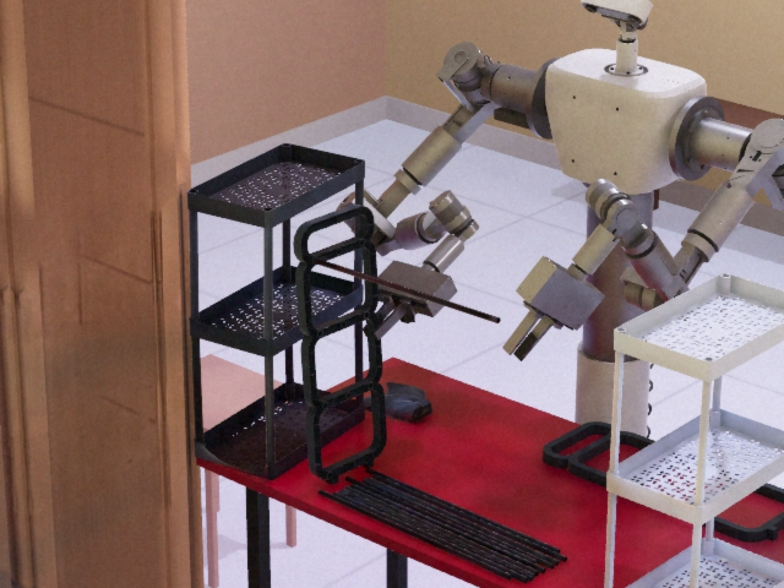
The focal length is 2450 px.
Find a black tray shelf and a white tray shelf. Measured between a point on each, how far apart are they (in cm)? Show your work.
Black tray shelf: at (259, 342), depth ≈ 490.9 cm
White tray shelf: at (756, 298), depth ≈ 448.1 cm
Difference in the image plane ≈ 93.8 cm
Depth difference = 490.9 − 448.1 = 42.8 cm
Distance = √(difference in the image plane² + depth difference²) = √(93.8² + 42.8²) = 103.1 cm
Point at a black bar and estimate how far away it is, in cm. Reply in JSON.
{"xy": [422, 537], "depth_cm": 478.2}
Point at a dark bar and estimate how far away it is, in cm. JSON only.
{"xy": [441, 301], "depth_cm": 458.9}
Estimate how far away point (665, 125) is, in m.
4.936
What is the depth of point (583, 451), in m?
5.093
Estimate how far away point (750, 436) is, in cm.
458.7
